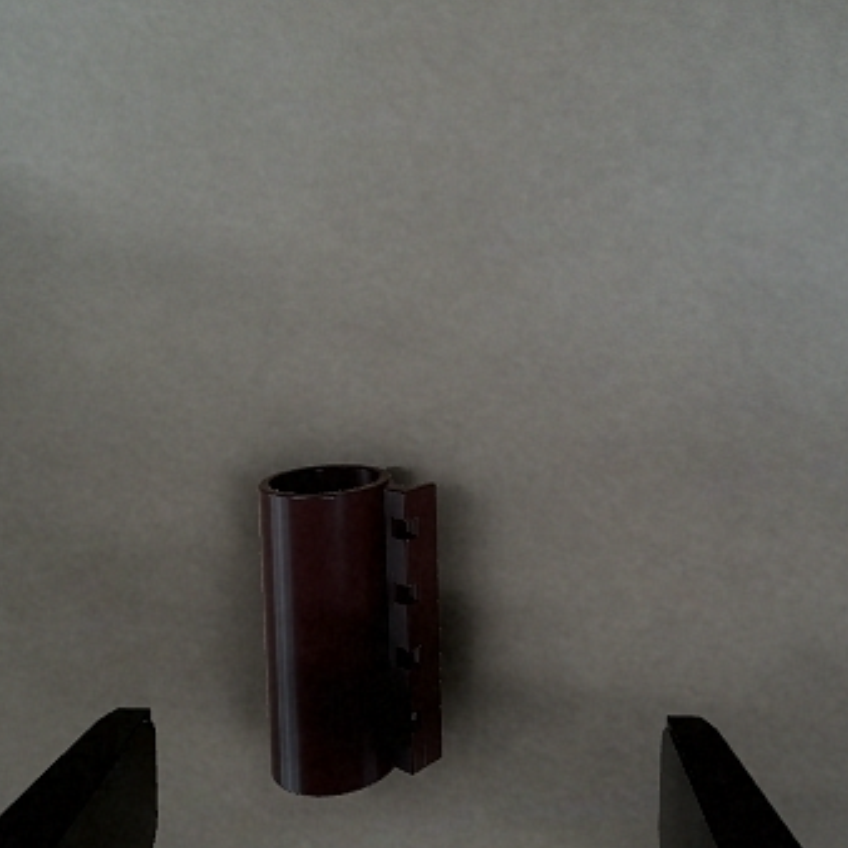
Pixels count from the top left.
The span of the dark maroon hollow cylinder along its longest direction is 65 mm.
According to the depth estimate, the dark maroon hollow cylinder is 185 mm from the camera.
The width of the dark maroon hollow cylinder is 35 mm.
